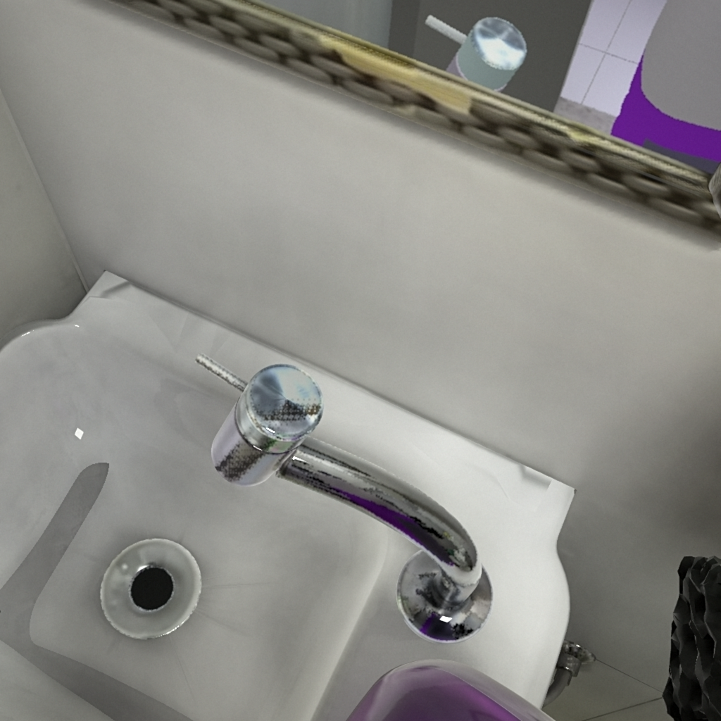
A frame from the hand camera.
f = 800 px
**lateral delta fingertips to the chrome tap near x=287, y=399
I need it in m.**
left: 0.025

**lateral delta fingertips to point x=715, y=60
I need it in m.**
right: 0.110

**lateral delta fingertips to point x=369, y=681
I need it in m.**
right: 0.008

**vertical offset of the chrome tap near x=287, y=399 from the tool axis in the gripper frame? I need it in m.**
down: 0.086

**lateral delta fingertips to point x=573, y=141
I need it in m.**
right: 0.078

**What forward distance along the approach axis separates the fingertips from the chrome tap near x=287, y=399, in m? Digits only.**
0.186

